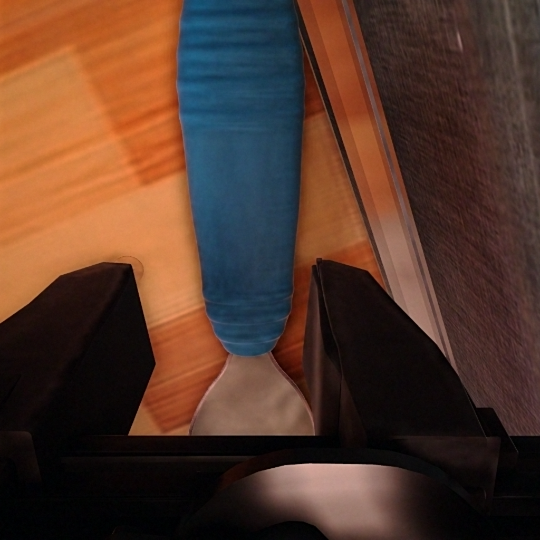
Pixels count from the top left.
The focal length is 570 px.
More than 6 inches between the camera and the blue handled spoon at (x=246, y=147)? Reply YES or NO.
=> NO
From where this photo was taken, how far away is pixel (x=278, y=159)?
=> 4.2 inches
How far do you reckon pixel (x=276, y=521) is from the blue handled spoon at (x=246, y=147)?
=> 2.7 inches
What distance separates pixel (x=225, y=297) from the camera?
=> 4.6 inches
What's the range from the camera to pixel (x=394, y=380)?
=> 2.6 inches
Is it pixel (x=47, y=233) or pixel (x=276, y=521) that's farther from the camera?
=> Pixel (x=47, y=233)
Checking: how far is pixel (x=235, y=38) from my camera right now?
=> 3.9 inches
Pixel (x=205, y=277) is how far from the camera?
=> 4.6 inches
